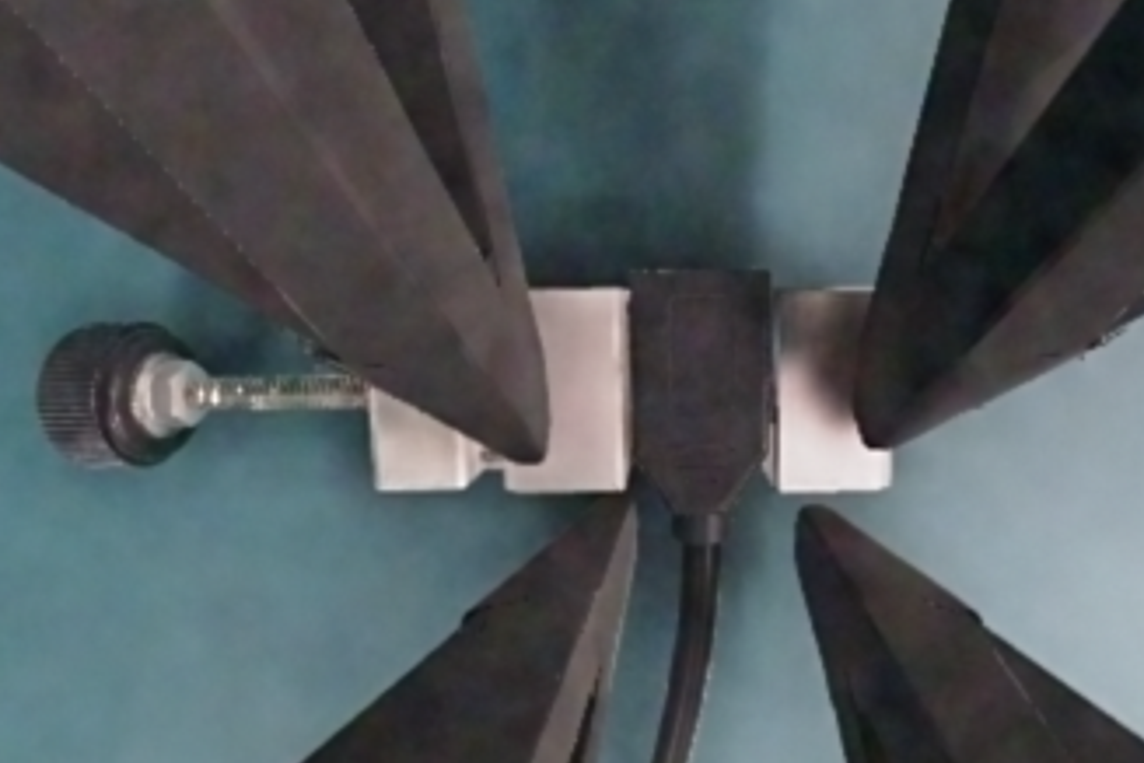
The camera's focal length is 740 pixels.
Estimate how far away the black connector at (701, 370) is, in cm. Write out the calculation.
True size ≈ 3.4 cm
Opposite edges: (701, 269), (701, 546)
Size in pixels = 546 − 269 = 277 px
Depth = focal length × true size / size in pixels = 740 × 3.4 / 277 = 9.1 cm
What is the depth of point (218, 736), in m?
0.115
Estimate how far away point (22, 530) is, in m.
0.112
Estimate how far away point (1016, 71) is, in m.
0.064
